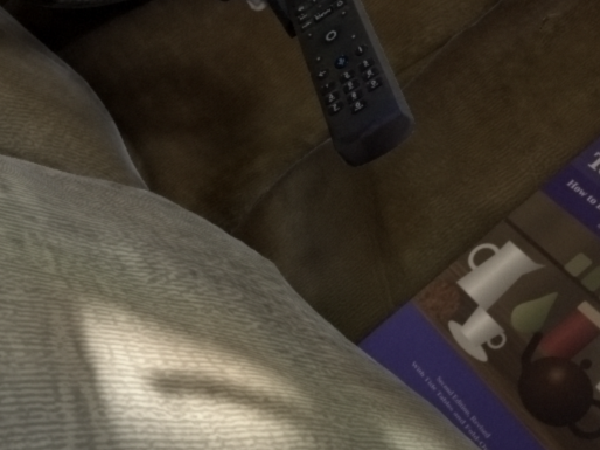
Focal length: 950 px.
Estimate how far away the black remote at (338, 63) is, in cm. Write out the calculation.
Physical size ≈ 4.7 cm
Edges: (310, 76), (380, 45)
Size in the image = √((380 − 310)² + (76 − 45)²) = 77 px
Depth = focal length × physical size / size in the image = 950 × 4.7 / 77 = 58.0 cm
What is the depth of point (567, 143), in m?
0.601
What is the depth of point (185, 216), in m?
0.493
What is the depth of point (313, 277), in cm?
64.5
